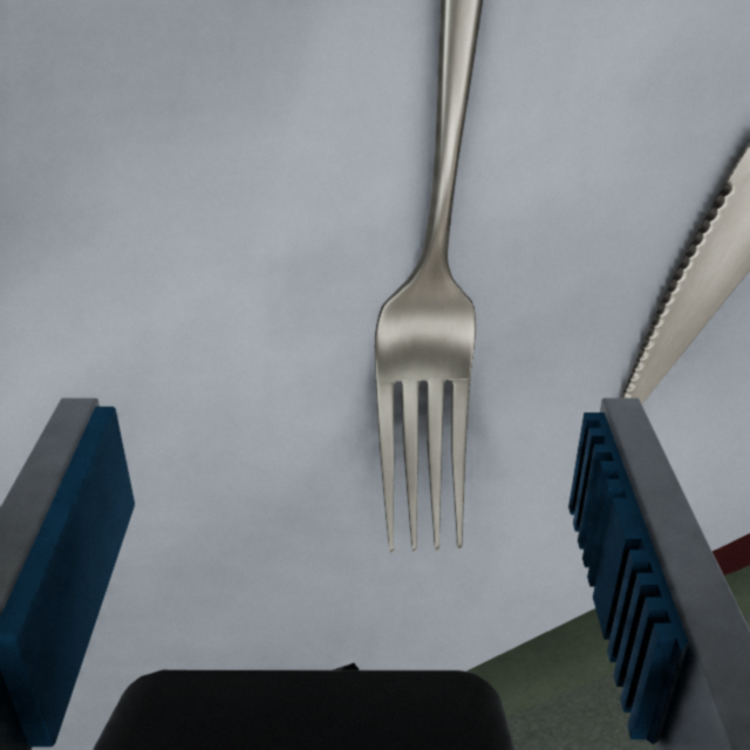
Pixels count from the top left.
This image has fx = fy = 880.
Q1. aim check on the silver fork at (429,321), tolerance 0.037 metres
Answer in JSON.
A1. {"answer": true}

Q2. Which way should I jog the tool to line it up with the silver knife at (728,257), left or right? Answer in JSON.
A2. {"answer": "right"}

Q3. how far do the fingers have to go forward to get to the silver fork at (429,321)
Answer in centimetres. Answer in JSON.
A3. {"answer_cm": 6.4}

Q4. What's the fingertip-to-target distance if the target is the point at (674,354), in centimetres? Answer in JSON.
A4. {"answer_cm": 10.7}

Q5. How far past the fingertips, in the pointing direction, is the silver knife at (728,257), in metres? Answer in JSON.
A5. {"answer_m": 0.070}

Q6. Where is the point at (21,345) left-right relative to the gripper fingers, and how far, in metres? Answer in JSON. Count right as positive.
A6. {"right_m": -0.074}

